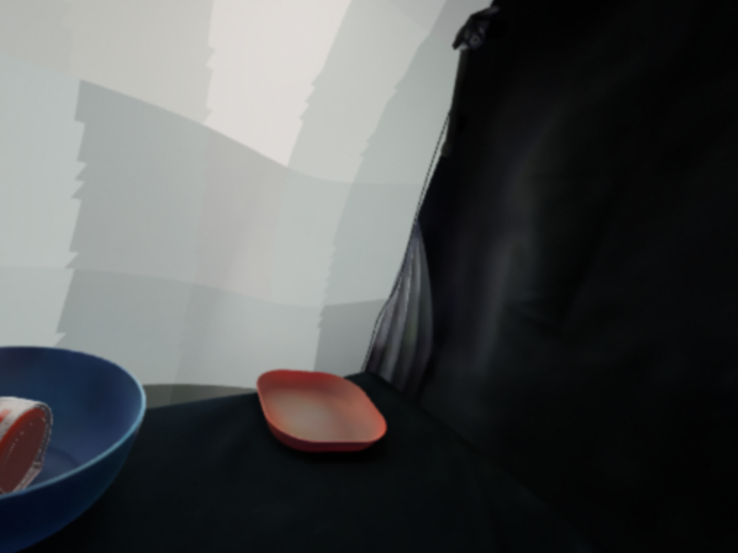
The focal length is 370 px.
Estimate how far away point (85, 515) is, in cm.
24.1
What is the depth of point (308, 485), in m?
0.32
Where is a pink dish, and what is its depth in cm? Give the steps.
Location: (308, 423)
Endpoints: (262, 410), (377, 410)
Apparent size = 377 - 262 = 115 px
Real size ~ 12.9 cm
Depth = focal length * real size / apparent size = 370 * 12.9 / 115 = 41.5 cm
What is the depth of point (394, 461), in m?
0.38
